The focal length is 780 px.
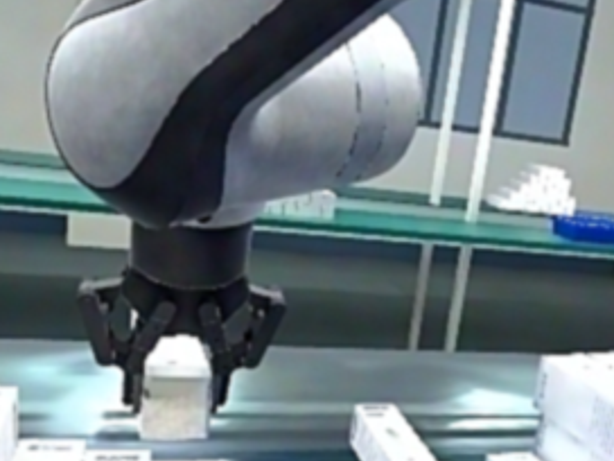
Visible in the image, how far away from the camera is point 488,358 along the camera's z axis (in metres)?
1.535

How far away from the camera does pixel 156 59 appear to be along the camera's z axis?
302 millimetres

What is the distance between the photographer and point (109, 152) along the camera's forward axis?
32.2cm

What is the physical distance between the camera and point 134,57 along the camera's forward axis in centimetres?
30.7

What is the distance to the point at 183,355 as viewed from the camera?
23.89 inches

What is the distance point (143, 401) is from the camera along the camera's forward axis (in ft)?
1.828

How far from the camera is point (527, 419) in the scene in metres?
1.240

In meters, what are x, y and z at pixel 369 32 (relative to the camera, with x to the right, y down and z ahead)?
(0.032, -0.092, 0.382)

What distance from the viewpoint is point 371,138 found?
0.383 metres

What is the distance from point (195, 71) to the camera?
294 mm
